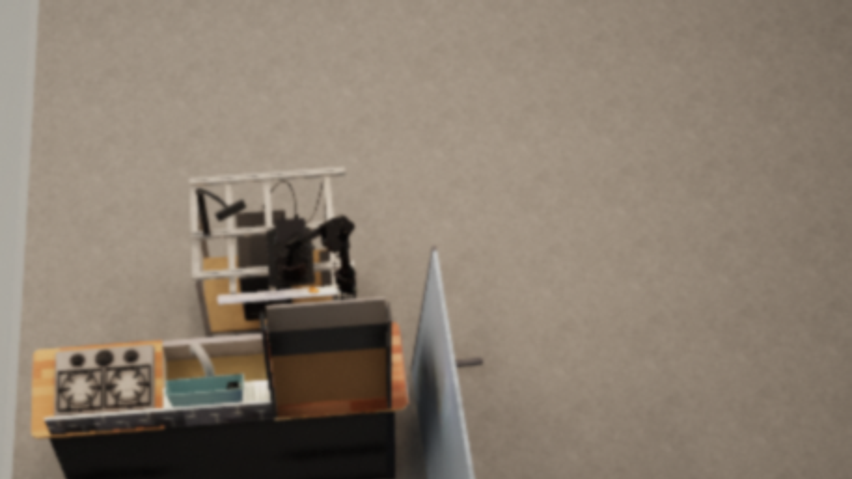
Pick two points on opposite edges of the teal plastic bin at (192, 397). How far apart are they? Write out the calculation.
Actual size ≈ 23.2 cm
Edge pixels: (164, 394), (243, 387)
Size in the image = √((243 − 164)² + (394 − 387)²) = 79 px
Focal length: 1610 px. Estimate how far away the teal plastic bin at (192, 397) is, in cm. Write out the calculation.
Distance = focal length × actual size / size in the image = 1610 × 23.2 / 79 = 472.8 cm
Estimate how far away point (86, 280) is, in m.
5.514
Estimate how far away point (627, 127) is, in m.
5.827
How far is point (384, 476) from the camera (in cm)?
510.0
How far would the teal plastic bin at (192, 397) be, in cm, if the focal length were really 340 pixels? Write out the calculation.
Distance = focal length × actual size / size in the image = 340 × 23.2 / 79 = 99.8 cm
